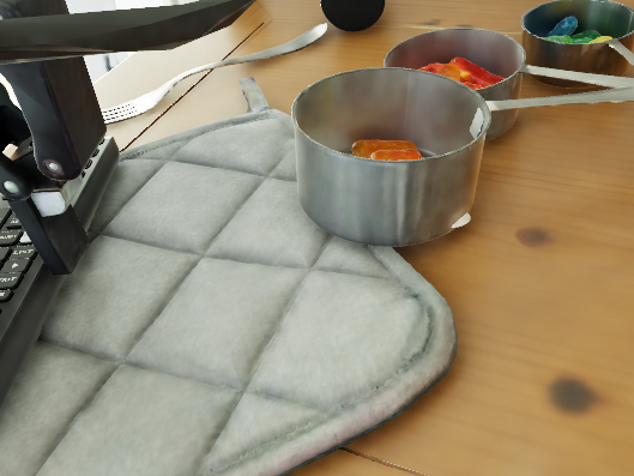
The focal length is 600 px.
Operator: Depth-wise, the spot at (320,119) or the large steel measuring cup seen at (342,193): which comes first? Answer in JSON.
Robot: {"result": "large steel measuring cup seen at (342,193)"}
Operator: Say how much deeper the fork seen at (305,40) sits than the spot at (61,65). Measure in centimeters. Answer in JSON.
Robot: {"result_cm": 23.3}
Operator: Estimate how far the red food seen at (466,72) lies from the spot at (215,11) in the physical scene. Measure in centimeters. Answer in JSON.
Robot: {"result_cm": 27.6}
Operator: Please report the distance between the lens and the spot at (291,323). Measure in centimeters. Answer in JSON.
Robot: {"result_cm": 21.8}
Operator: How far is the spot at (628,95) from where the picture was taken in centimeters? Answer in JSON.
Robot: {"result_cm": 25.4}
